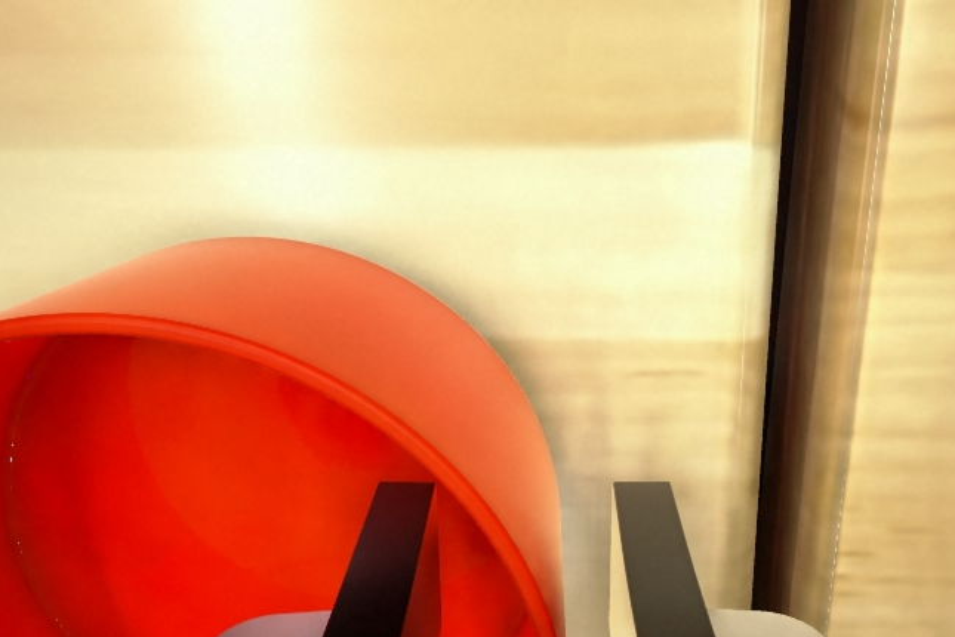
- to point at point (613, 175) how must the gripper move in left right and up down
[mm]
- Right by 12 mm; up by 45 mm.
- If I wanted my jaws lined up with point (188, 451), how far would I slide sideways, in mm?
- Left by 50 mm.
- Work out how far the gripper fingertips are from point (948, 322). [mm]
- Roughly 66 mm.
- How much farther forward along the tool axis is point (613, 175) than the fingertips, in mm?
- Roughly 20 mm.
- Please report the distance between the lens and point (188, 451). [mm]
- Roughly 141 mm.
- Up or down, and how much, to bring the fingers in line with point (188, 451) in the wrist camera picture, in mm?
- Up by 6 mm.
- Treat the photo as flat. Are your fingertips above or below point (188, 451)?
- Below.
